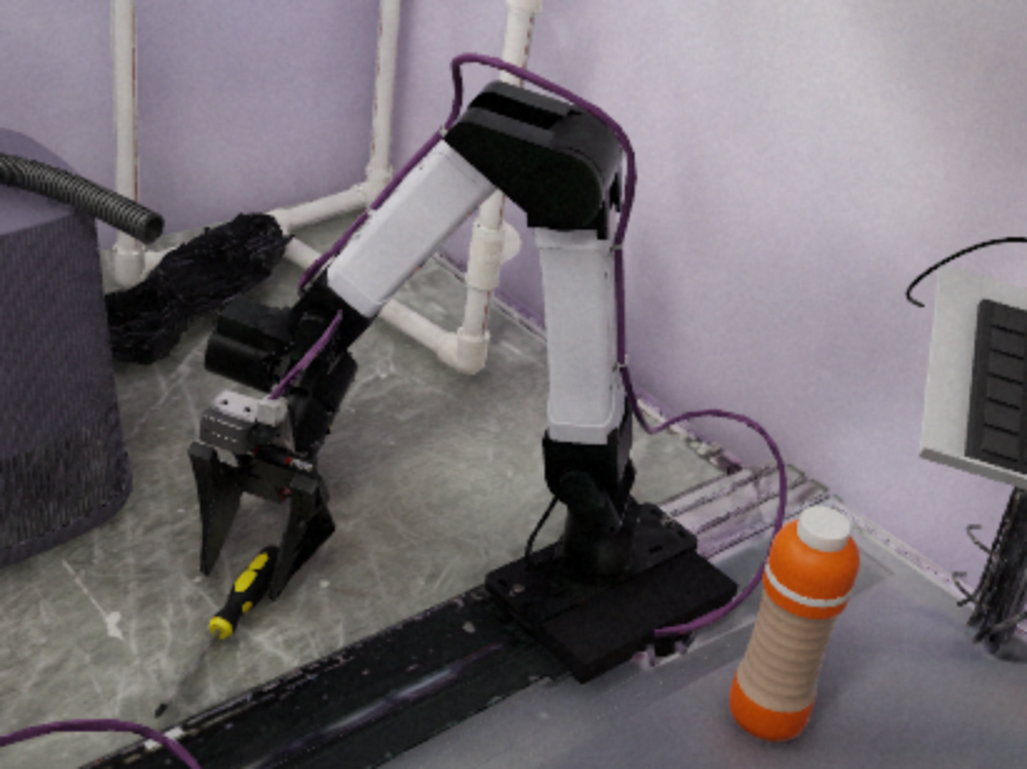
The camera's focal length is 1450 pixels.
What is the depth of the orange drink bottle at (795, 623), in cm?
106.0
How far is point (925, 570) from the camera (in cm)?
136.6
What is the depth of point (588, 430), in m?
1.174
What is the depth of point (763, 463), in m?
1.474
